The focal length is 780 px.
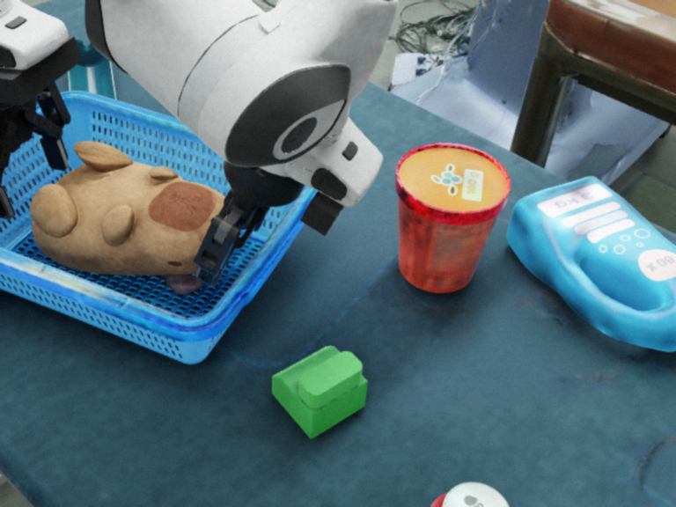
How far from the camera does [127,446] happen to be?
0.68 meters

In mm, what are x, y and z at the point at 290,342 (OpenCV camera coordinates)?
(-48, 89, 779)

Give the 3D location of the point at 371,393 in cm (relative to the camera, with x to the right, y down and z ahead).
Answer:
(3.1, 13.2, 73.9)

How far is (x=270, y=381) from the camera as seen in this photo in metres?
0.74

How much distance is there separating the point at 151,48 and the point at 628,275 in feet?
1.72

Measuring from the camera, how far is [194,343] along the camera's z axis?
700mm

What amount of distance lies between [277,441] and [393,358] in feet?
0.48

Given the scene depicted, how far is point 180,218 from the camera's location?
743 millimetres

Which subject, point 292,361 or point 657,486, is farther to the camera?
point 292,361

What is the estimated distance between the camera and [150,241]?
0.75 metres

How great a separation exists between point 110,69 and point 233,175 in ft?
1.68

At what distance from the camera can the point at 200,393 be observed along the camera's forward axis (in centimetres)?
72.9

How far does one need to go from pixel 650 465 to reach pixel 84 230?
1.861 feet

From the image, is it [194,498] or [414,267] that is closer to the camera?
[194,498]

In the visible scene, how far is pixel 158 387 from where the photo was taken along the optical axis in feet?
2.40

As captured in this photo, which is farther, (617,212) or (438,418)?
(617,212)

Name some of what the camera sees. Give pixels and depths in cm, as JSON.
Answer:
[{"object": "blue detergent bottle", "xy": [612, 262], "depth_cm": 80.0}, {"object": "tan plush animal", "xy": [143, 222], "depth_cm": 75.1}, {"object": "green block", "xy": [326, 379], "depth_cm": 67.6}, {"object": "red canister", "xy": [455, 261], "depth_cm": 80.0}]

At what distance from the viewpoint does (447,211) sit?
2.434ft
